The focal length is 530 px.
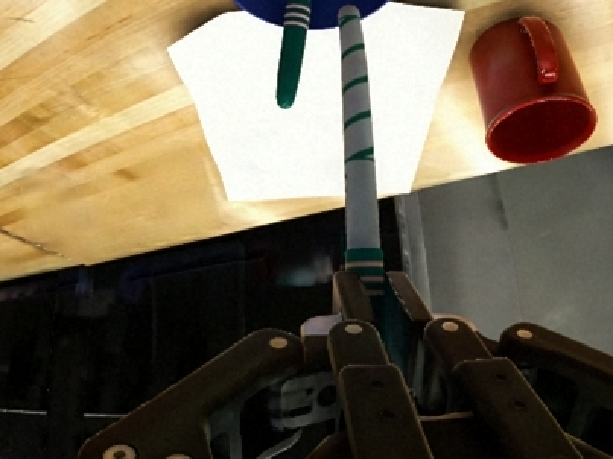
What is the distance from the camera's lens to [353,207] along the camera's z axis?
168 millimetres

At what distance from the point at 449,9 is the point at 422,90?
10.4 cm

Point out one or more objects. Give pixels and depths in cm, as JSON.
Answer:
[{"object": "green striped marker", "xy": [358, 81], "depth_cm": 17.5}, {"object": "red mug", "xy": [540, 122], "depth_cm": 39.1}]

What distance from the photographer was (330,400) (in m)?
0.119

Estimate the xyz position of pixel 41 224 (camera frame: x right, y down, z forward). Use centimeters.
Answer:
(-35.8, -0.7, 65.2)

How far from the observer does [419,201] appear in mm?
1489

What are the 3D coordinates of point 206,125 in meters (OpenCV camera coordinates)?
(-0.090, -0.094, 0.465)

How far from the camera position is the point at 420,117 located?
46.4cm

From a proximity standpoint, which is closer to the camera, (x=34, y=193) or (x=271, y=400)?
(x=271, y=400)

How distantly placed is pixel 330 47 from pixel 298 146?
144mm

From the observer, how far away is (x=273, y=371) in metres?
0.107

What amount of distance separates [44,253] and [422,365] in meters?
0.761

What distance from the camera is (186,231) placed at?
689 mm

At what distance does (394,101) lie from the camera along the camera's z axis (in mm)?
440

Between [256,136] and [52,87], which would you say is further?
[256,136]

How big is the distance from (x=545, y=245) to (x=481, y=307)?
31.0cm

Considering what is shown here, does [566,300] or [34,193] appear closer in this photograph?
[34,193]

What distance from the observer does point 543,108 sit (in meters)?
0.393
